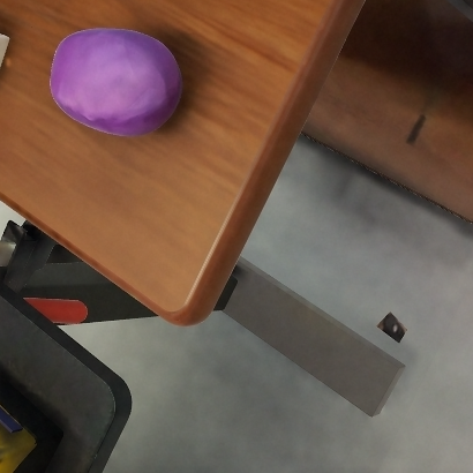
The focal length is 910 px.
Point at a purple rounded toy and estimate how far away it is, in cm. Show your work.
Pixel: (110, 69)
Endpoints: (51, 68), (180, 94)
Apparent span = √((180 - 51)² + (94 - 68)²) = 132 px
Physical span ≈ 6.8 cm
Depth = focal length · physical span / apparent span = 910 · 6.8 / 132 = 46.9 cm
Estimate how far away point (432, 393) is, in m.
1.152
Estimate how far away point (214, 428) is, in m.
1.320
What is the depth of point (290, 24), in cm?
45.8
